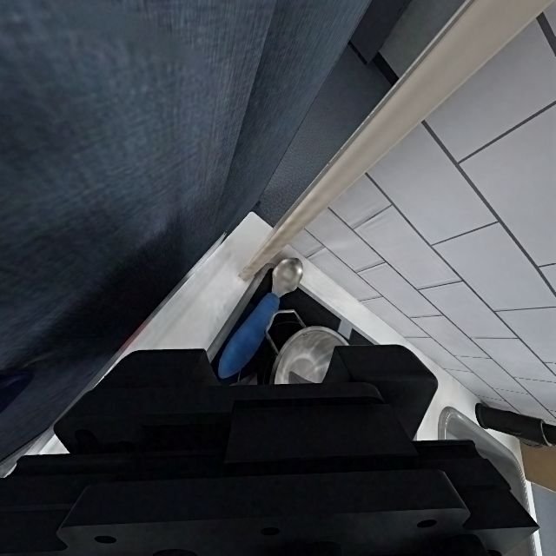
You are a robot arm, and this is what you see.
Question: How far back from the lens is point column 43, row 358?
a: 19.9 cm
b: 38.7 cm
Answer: a

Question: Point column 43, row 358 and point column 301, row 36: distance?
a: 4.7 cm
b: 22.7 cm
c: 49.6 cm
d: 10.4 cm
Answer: c

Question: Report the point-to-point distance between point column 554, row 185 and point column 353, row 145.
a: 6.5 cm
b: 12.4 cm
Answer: b

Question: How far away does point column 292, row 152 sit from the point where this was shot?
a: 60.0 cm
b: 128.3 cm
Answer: b

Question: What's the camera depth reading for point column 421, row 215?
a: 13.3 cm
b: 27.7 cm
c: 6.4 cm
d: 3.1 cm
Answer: a

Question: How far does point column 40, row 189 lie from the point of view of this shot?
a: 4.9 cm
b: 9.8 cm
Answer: b

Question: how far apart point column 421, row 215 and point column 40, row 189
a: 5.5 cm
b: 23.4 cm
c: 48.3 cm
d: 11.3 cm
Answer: b

